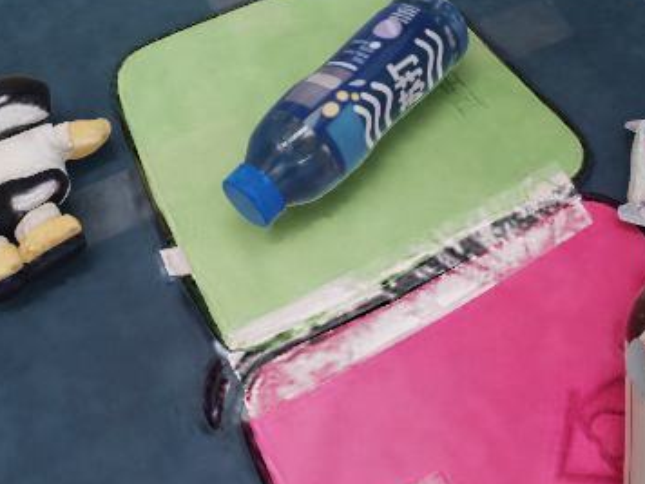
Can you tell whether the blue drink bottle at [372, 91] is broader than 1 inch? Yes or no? yes
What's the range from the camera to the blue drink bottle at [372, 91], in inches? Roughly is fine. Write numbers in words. fifteen inches
